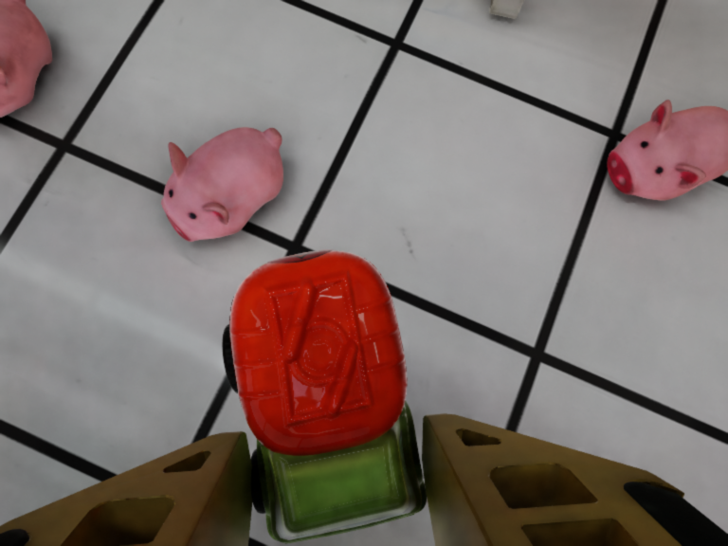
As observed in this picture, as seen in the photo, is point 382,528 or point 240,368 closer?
point 240,368

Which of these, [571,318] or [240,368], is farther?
[571,318]

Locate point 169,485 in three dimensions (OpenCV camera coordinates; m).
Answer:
(-0.027, 0.029, 0.073)

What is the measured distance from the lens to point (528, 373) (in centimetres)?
19.6

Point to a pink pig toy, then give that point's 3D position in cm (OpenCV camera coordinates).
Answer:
[247,156], at (-4.0, -4.0, 18.2)

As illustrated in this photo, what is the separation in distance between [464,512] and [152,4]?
9.32 inches

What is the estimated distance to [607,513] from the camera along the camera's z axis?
0.061m

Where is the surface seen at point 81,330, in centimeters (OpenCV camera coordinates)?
(-10.2, 2.1, 19.1)

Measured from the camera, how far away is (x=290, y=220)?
205 mm

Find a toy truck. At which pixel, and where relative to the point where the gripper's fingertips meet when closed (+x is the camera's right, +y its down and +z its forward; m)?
(344, 455), offset (0.002, -0.005, -0.019)

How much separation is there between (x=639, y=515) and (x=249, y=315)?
5.4 centimetres

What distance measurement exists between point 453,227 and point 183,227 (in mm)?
101

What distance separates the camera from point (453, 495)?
2.85 inches

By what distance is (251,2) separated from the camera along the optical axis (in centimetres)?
22.7

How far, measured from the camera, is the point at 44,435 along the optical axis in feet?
0.596

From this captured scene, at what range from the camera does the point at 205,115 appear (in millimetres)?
213

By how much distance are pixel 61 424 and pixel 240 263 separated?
0.082 m

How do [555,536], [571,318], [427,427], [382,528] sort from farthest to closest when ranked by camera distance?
1. [571,318]
2. [382,528]
3. [427,427]
4. [555,536]

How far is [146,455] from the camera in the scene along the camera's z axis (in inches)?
7.17
